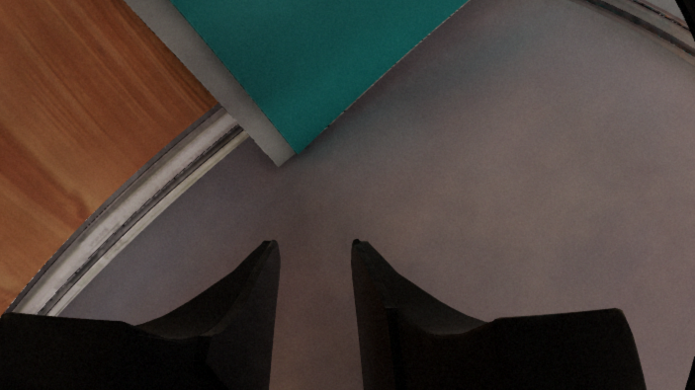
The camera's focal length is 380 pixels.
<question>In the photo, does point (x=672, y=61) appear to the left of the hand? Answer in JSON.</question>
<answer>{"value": false}</answer>
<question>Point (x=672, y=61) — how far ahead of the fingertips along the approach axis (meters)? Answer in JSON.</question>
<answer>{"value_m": 0.164}</answer>
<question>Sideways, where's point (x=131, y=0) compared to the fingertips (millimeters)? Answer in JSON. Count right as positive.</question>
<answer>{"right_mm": -85}</answer>
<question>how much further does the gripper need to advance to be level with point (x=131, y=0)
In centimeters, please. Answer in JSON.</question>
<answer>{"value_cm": 8.6}</answer>
